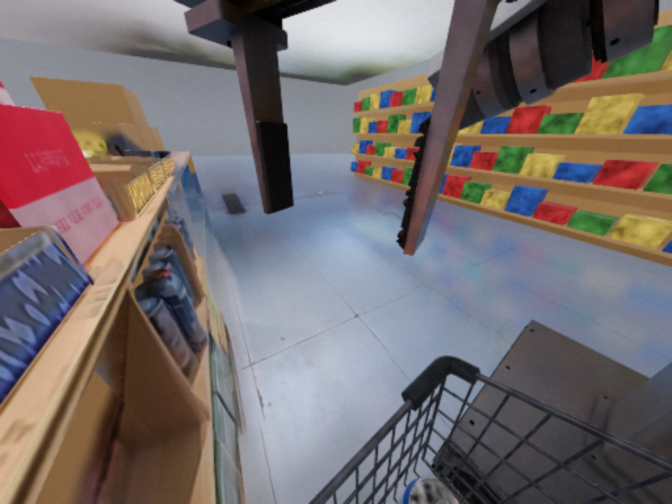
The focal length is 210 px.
Prompt: Depth of the grey wire shopping cart at <411, 395> from the viewer?
Response: The grey wire shopping cart at <411, 395> sits about 226 mm away.

Prompt: Estimate the camera's range to point <445, 95>.
Response: It's roughly 60 mm from the lens.

Prompt: Need depth of point <584, 444> from the camera.
Response: Close to 406 mm.

Prompt: I want to know how far point <574, 38> is from the camera.
Response: The depth is 171 mm.

Prompt: Estimate the real-world distance between point <650, 385> and point <445, 95>.
Response: 696 mm

